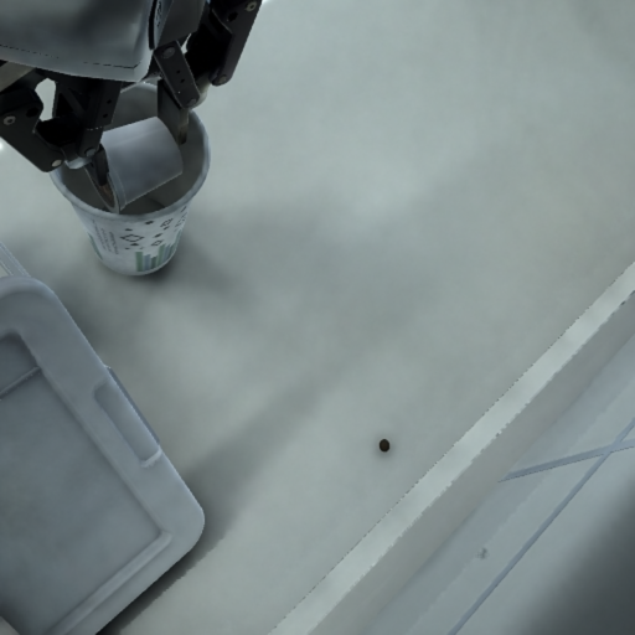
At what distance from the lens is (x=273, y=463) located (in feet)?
1.55

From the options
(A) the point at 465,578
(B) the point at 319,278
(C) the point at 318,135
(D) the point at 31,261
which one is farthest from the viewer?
(C) the point at 318,135

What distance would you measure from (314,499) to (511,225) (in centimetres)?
26.6

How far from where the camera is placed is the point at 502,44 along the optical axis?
63.0cm

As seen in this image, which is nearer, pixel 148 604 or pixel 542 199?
pixel 148 604

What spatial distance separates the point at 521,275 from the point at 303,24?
0.27m

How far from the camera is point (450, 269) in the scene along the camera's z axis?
546mm

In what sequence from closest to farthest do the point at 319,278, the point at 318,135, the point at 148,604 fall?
1. the point at 148,604
2. the point at 319,278
3. the point at 318,135

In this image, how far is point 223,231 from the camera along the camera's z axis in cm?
51.9

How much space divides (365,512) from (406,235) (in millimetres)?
208

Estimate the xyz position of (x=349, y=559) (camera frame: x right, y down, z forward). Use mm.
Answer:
(19, 146, 435)

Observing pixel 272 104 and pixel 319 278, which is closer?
pixel 319 278

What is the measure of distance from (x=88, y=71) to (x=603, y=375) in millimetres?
321

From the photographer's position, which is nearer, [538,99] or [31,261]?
[31,261]

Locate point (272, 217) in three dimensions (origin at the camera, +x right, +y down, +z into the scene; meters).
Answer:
(-0.033, -0.073, 0.530)

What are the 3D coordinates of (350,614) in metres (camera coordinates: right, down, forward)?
(0.016, 0.143, 0.349)

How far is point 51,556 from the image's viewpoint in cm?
38.2

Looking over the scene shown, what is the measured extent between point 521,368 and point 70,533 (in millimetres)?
327

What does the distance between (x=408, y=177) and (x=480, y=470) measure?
0.26 metres

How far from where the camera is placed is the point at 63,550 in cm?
38.6

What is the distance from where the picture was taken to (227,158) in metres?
0.54

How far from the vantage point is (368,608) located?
352mm

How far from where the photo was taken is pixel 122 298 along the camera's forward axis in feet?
1.60
